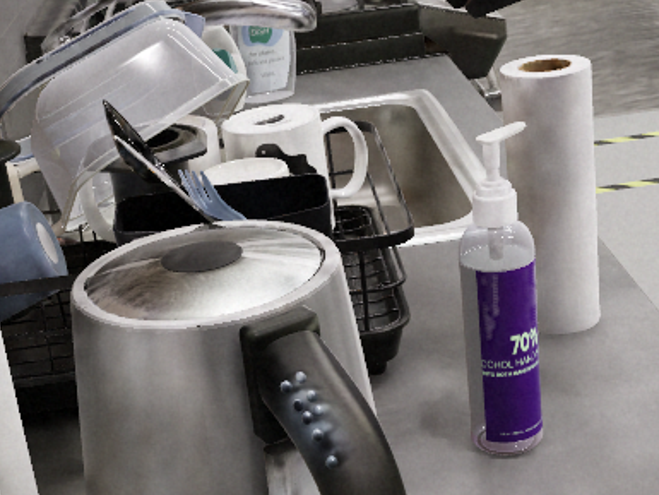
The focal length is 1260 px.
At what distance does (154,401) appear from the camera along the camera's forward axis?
508 millimetres

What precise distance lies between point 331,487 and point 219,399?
0.066 m

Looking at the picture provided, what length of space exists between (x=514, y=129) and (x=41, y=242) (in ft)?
1.179

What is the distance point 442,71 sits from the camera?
1.809m

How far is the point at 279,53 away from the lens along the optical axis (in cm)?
173.5

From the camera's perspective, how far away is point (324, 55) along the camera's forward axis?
1.878 meters

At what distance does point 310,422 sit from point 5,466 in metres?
0.387

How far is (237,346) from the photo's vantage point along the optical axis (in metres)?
0.501

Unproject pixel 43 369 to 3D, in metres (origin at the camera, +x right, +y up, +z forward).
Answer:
(-0.227, -0.096, 0.994)

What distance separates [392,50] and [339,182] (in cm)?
27.7

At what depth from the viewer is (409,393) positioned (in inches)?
36.39

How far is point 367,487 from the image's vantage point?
1.517 ft

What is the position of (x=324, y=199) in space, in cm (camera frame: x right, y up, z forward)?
(-0.4, 3.5, 91.7)

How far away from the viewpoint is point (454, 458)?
0.834 metres
